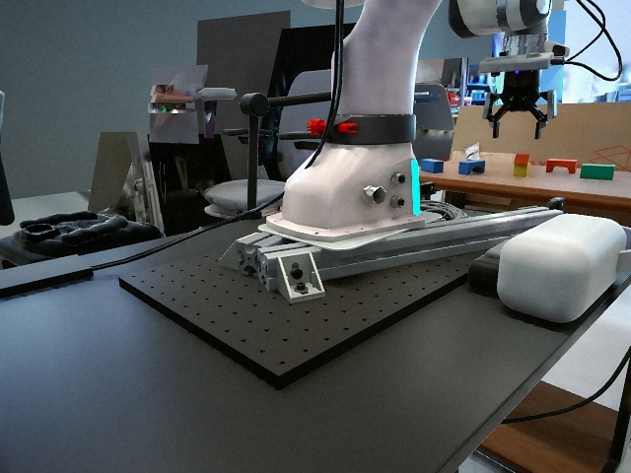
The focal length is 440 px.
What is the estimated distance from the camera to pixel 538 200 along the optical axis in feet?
2.837

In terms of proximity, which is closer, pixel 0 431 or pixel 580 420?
pixel 0 431

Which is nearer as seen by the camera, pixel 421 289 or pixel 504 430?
pixel 421 289

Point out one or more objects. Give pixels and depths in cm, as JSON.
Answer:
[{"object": "red arch", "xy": [570, 167], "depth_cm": 101.8}, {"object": "blue arch", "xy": [466, 168], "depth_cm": 104.2}, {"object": "white rounded box", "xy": [567, 262], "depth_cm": 39.3}]

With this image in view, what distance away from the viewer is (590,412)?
1.270 meters

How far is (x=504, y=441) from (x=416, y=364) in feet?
3.285

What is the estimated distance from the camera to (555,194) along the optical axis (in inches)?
33.09

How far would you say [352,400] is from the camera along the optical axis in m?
0.319

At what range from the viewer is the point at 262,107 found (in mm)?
844

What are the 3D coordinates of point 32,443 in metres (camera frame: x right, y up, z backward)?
(-0.183, -0.134, -0.284)

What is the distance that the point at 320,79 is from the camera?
2132mm

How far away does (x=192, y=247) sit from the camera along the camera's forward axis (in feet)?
2.266

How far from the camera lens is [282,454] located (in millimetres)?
271

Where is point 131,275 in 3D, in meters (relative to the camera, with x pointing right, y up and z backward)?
(-0.227, -0.048, -0.542)

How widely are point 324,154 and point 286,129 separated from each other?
1748 millimetres

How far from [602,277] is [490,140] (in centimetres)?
94.7

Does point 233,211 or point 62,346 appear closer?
point 62,346

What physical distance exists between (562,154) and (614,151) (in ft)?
0.381
